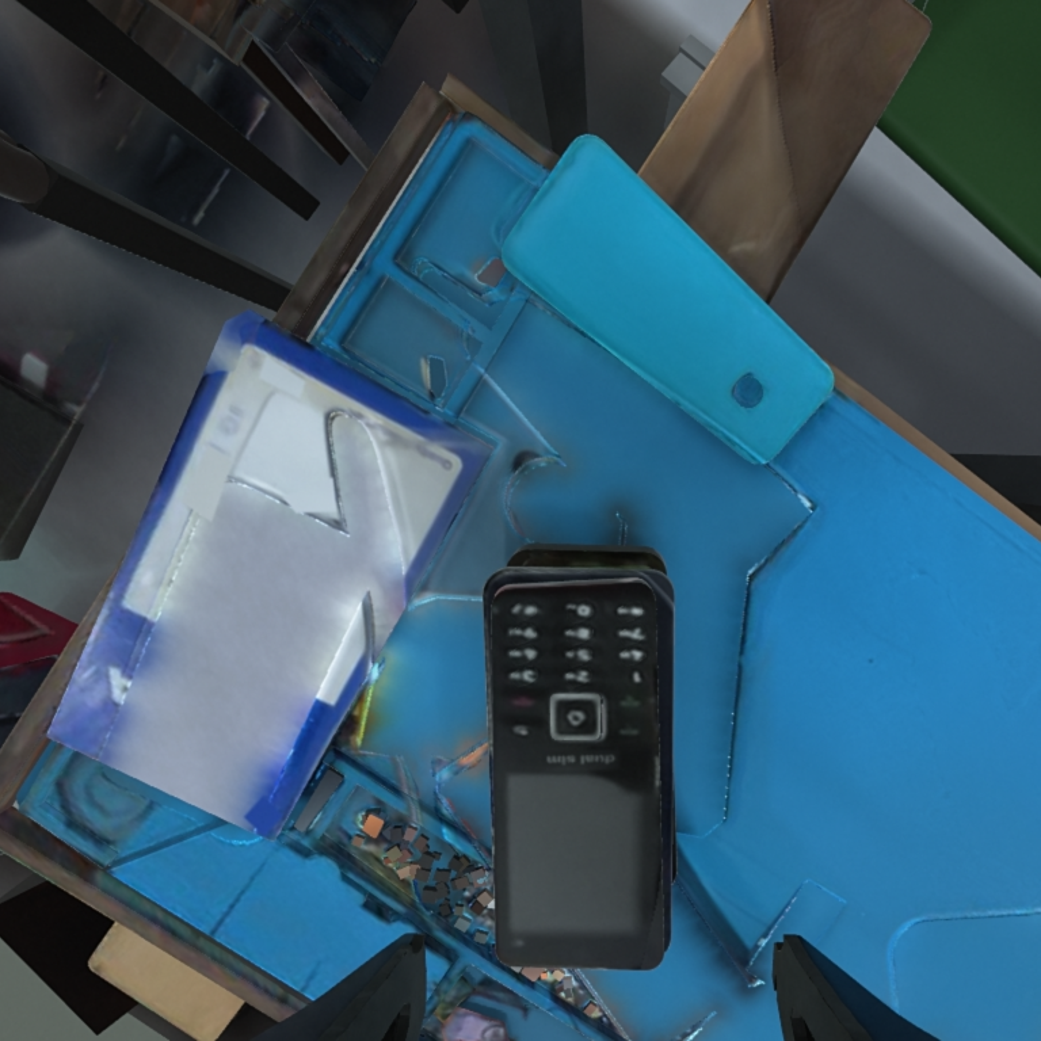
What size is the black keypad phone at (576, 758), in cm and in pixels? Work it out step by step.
True size ≈ 12.9 cm
Edge pixels: (574, 580), (579, 969)
Size in pixels = √((579 − 574)² + (969 − 580)²) = 389 px
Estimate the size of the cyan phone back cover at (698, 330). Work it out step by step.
True size ≈ 13.0 cm
Edge pixels: (539, 191), (803, 423)
Size in pixels = √((803 − 539)² + (423 − 191)²) = 351 px
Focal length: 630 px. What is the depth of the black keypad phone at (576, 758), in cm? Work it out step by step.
Distance from the camera = focal length × true size ÷ size in pixels = 630 × 12.9 ÷ 389 = 20.9 cm
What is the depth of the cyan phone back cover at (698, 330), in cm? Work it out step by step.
Distance from the camera = focal length × true size ÷ size in pixels = 630 × 13.0 ÷ 351 = 23.3 cm
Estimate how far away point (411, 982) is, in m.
0.120
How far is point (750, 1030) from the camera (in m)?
0.280
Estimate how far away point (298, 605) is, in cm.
24.5
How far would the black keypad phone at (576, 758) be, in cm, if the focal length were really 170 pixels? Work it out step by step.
Distance from the camera = focal length × true size ÷ size in pixels = 170 × 12.9 ÷ 389 = 5.6 cm
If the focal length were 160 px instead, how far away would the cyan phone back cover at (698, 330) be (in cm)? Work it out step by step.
Distance from the camera = focal length × true size ÷ size in pixels = 160 × 13.0 ÷ 351 = 5.9 cm
